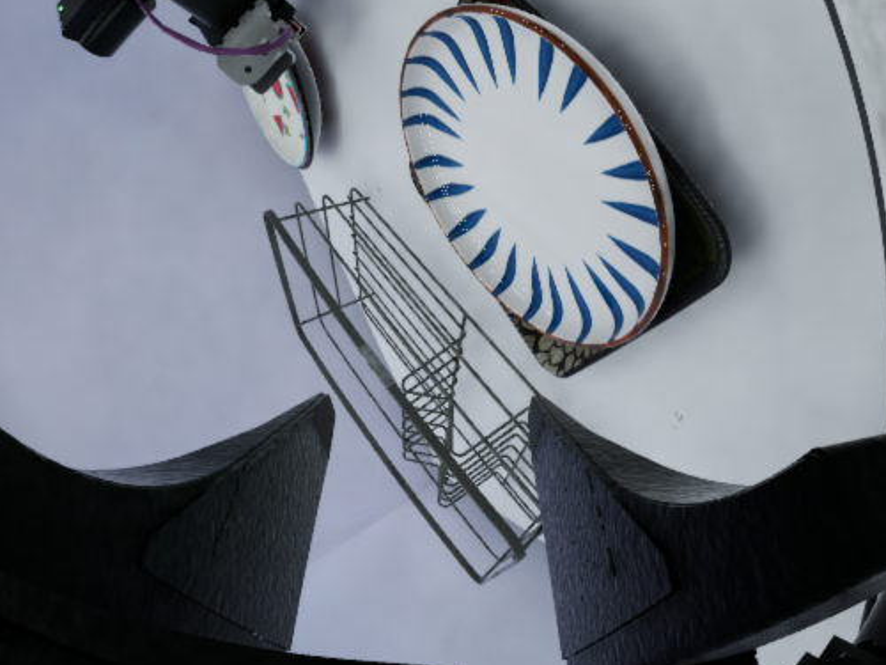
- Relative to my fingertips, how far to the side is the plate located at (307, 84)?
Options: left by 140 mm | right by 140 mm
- left by 140 mm
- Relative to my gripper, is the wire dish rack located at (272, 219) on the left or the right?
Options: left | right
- left
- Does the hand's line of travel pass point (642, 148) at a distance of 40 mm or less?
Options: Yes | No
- No
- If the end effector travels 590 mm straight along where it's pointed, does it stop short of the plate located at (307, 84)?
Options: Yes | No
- No
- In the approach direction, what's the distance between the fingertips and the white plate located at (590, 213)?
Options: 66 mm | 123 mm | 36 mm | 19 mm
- 123 mm
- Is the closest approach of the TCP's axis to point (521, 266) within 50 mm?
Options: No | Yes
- No
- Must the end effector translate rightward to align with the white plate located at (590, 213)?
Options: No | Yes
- Yes
